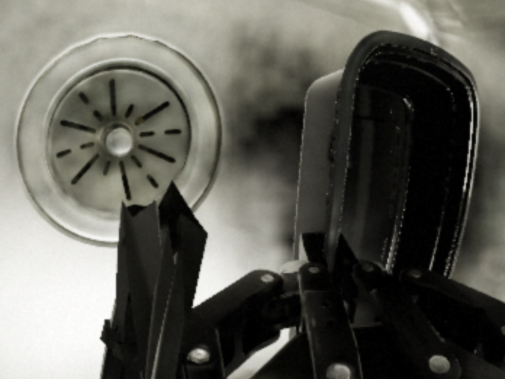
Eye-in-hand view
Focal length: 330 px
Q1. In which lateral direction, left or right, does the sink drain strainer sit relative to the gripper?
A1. left

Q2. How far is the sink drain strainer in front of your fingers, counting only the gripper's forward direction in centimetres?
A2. approx. 1.5 centimeters

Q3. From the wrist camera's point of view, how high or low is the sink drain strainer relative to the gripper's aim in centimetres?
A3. up by 5.8 centimeters

